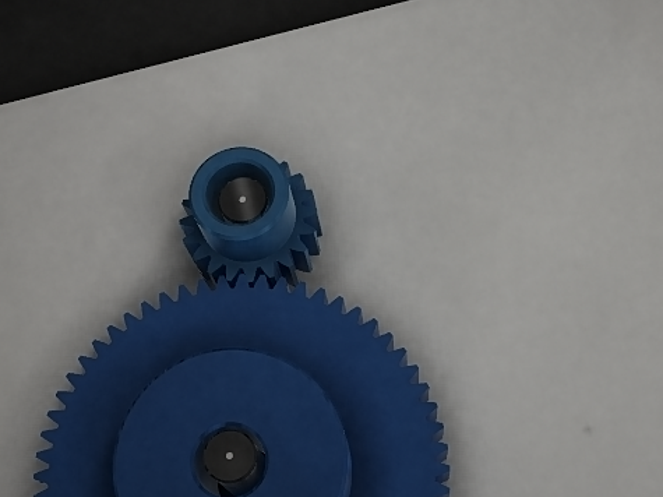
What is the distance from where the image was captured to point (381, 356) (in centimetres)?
17.7

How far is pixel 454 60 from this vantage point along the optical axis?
204 mm

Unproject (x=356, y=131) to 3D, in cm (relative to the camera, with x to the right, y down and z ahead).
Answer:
(0.4, -2.0, 20.1)

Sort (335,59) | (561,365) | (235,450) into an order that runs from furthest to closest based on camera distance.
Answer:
(335,59)
(561,365)
(235,450)

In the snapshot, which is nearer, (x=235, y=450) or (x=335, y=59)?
(x=235, y=450)

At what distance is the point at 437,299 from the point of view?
18.9 cm

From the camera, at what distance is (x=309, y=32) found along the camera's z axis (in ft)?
0.68

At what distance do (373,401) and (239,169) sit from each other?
0.137ft

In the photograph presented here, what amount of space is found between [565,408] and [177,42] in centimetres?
9.8

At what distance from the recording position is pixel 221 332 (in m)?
0.18

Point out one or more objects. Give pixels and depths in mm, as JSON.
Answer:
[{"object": "large blue gear", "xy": [120, 468], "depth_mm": 163}]

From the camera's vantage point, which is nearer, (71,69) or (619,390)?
(619,390)

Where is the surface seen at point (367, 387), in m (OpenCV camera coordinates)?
(0.006, 0.021, 0.175)

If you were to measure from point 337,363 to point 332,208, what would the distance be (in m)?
0.03

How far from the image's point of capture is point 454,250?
192mm

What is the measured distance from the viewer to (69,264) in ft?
0.64

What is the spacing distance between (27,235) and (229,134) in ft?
0.13

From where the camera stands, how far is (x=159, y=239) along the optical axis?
0.20m
